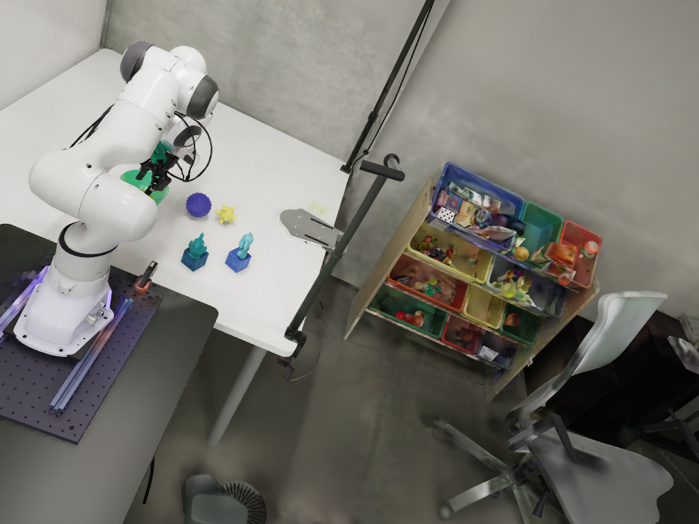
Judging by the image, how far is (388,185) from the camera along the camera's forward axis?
2856 millimetres

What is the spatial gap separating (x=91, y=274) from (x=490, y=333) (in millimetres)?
2282

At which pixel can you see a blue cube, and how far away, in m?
[241, 264], 1.865 m

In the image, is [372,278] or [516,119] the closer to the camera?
[516,119]

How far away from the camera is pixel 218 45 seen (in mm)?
2454

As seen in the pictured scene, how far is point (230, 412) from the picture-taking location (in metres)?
2.087

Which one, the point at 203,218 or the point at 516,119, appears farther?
the point at 516,119

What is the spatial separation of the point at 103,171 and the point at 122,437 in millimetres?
561

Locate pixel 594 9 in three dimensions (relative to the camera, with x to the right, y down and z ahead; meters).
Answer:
(0.955, -0.985, 2.261)

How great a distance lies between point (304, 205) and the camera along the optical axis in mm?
2306

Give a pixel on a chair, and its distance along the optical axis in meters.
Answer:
[560,455], 2.313 meters

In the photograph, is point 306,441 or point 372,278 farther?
point 372,278

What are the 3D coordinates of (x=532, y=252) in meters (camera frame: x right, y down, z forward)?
(0.846, -0.046, 2.682)

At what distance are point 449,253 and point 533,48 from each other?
92.5 centimetres

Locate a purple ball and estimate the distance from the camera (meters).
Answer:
(198, 209), 1.937 meters

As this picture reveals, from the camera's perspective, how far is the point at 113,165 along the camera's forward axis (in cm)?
120.3

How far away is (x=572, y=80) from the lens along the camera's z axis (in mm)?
2435

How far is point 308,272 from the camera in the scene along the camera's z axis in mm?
2025

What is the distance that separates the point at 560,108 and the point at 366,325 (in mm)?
1411

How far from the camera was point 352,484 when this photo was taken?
93.01 inches
